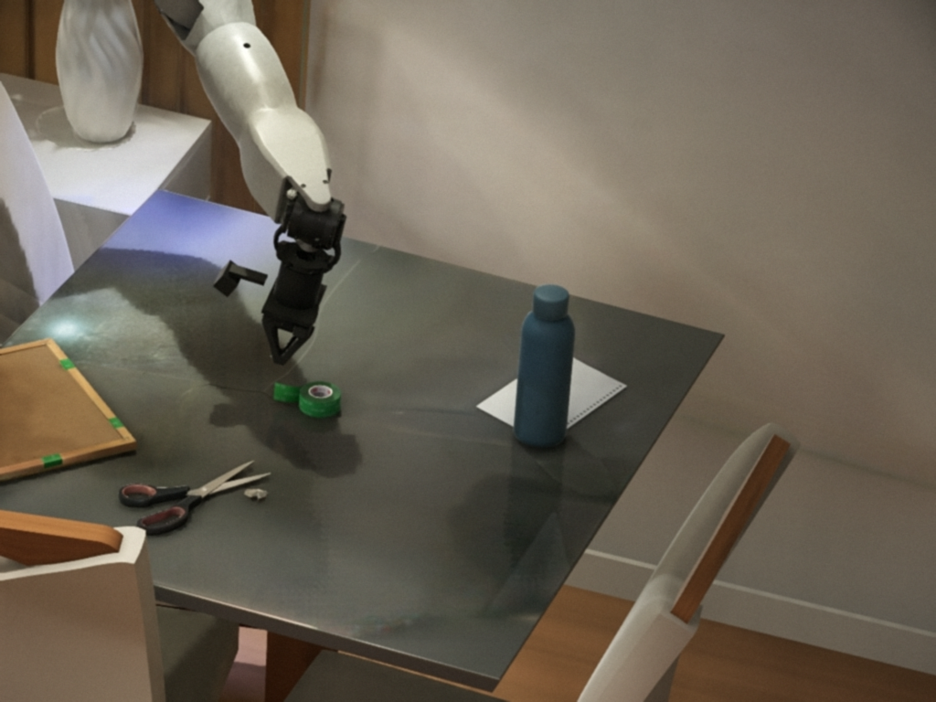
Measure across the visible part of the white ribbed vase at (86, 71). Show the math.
Real size: about 12.8 cm
Opposite edges: (56, 71), (142, 71)
Apparent size = 142 - 56 = 86 px
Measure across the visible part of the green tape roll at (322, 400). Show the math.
Real size: about 8.9 cm
Opposite edges: (273, 399), (340, 399)
Apparent size = 340 - 273 = 67 px
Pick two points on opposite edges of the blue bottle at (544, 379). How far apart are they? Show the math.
Real size: about 6.9 cm
Opposite edges: (517, 377), (571, 381)
Apparent size = sqrt((571 - 517)^2 + (381 - 377)^2) = 54 px
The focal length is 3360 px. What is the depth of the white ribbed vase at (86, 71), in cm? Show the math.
Depth = focal length * real size / apparent size = 3360 * 12.8 / 86 = 500.1 cm
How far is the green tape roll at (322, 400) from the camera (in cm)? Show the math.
Depth = focal length * real size / apparent size = 3360 * 8.9 / 67 = 446.3 cm
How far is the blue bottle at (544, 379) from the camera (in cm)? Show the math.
Depth = focal length * real size / apparent size = 3360 * 6.9 / 54 = 429.3 cm
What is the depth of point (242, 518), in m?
4.157
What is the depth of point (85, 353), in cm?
446.6
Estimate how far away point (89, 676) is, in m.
4.017
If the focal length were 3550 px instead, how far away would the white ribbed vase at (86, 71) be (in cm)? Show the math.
Depth = focal length * real size / apparent size = 3550 * 12.8 / 86 = 528.4 cm
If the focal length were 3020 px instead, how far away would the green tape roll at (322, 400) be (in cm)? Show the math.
Depth = focal length * real size / apparent size = 3020 * 8.9 / 67 = 401.2 cm
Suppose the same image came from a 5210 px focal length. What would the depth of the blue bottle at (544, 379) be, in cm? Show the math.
Depth = focal length * real size / apparent size = 5210 * 6.9 / 54 = 665.7 cm
